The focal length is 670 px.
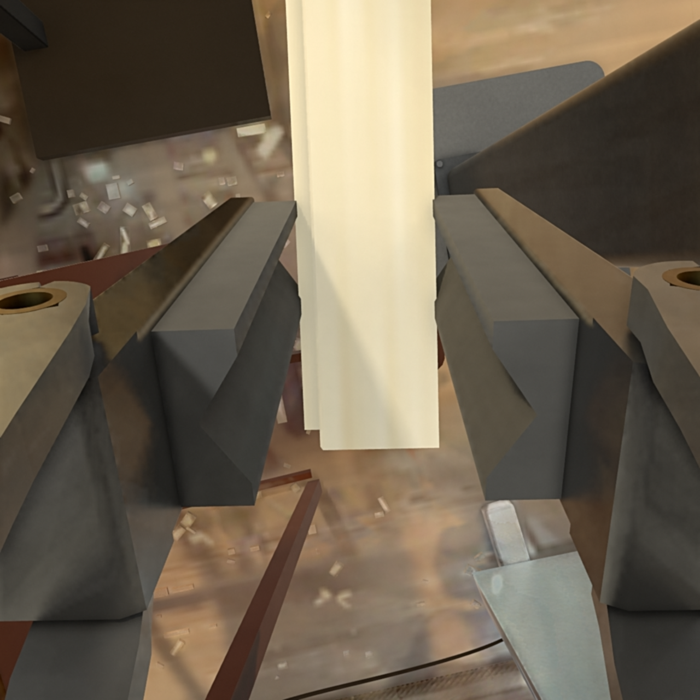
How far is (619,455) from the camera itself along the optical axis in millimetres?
50

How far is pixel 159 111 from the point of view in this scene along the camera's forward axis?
107.1 cm

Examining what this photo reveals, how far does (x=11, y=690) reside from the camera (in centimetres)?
5.1

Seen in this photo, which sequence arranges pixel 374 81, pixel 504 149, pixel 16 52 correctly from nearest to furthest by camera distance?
pixel 374 81 < pixel 504 149 < pixel 16 52

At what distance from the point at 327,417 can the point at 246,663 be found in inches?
19.46

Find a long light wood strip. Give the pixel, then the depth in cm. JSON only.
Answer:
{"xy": [368, 81], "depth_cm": 11.0}

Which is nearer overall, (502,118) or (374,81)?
(374,81)

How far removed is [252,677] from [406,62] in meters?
0.547

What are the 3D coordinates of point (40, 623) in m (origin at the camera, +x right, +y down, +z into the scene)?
(-0.026, 0.023, 0.057)

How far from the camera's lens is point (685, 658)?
0.166 feet

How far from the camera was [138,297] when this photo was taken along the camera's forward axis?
6.7 cm

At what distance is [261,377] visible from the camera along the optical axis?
0.083 meters

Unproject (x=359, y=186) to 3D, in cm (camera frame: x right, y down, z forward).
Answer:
(0.2, -2.7, 11.3)

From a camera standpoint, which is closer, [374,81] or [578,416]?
[578,416]

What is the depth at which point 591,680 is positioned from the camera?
0.866 meters

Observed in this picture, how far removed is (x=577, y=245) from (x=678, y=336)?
42mm

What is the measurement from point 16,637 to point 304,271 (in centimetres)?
20.9

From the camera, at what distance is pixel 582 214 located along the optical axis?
614 millimetres
